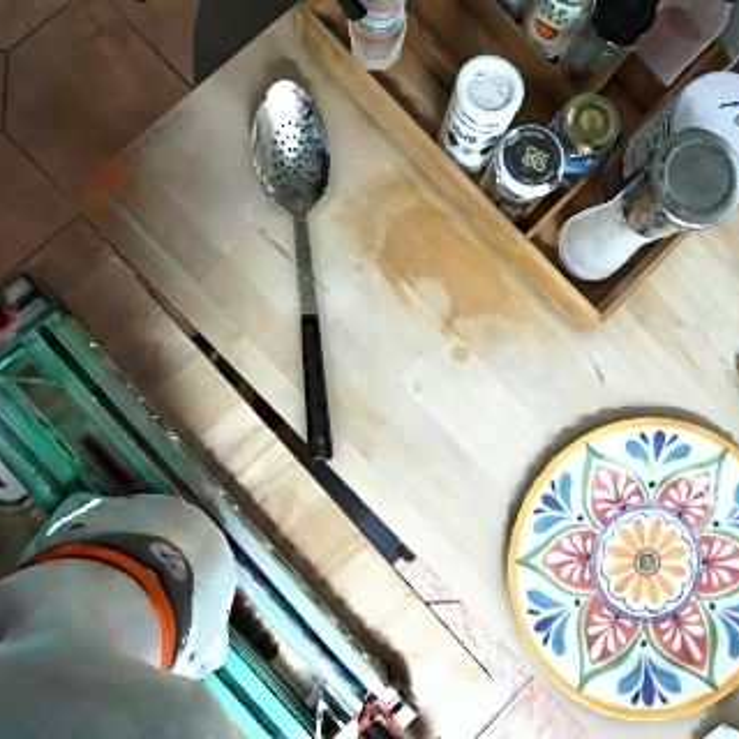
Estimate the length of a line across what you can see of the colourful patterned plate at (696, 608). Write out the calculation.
True size ~ 26.5 cm
Opposite edges: (648, 418), (648, 719)
Size in pixels = 719 - 418 = 301 px
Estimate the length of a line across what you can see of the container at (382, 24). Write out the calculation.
True size ~ 4.3 cm
Opposite edges: (348, 34), (403, 34)
Size in pixels = 403 - 348 = 55 px
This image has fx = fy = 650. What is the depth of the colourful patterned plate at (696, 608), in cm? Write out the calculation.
Depth = focal length * true size / size in pixels = 650 * 26.5 / 301 = 57.2 cm
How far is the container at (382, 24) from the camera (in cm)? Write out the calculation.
Depth = focal length * true size / size in pixels = 650 * 4.3 / 55 = 50.8 cm
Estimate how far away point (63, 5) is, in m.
1.435
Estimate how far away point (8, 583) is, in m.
0.328
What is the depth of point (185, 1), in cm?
147.2
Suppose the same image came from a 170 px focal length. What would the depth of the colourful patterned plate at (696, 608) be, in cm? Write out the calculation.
Depth = focal length * true size / size in pixels = 170 * 26.5 / 301 = 15.0 cm
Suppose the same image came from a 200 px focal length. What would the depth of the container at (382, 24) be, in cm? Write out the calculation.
Depth = focal length * true size / size in pixels = 200 * 4.3 / 55 = 15.6 cm
